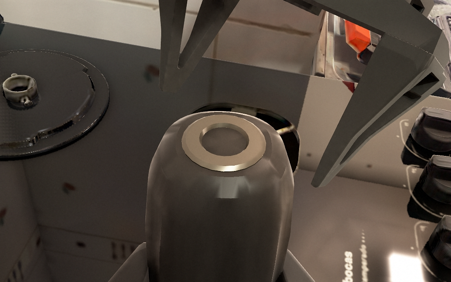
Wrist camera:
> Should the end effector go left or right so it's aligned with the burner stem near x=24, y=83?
left
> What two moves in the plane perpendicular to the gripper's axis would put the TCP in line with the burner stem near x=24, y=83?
7.4 inches left / 4.5 inches down
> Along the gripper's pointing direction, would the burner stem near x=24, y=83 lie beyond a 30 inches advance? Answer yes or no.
no
